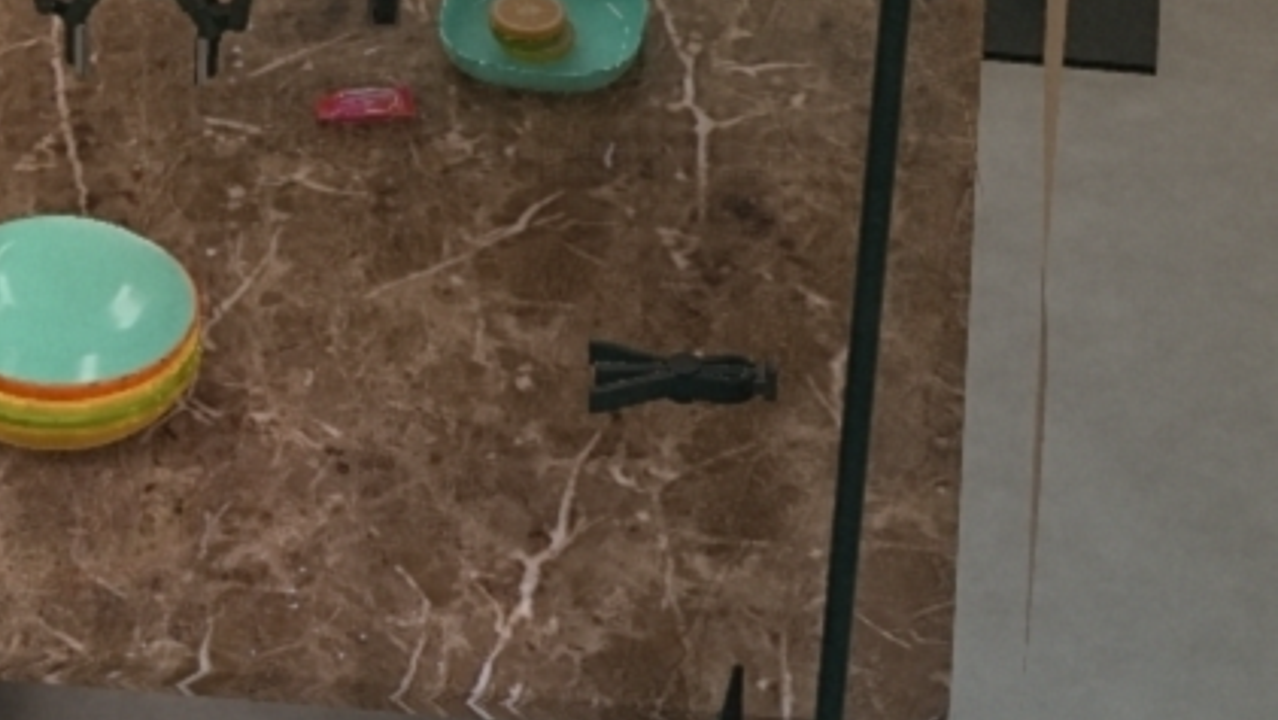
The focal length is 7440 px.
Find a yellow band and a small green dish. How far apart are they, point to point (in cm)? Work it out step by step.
Yellow band: pixel (162, 378), depth ≈ 449.6 cm
Small green dish: pixel (617, 34), depth ≈ 489.2 cm
Offset across the image ≈ 38.2 cm
Depth offset = 489.2 − 449.6 = 39.6 cm
Distance = √(offset across the image² + depth offset²) = √(38.2² + 39.6²) = 55.0 cm
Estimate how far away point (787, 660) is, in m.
4.396
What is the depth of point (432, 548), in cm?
447.5
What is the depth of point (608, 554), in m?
4.473
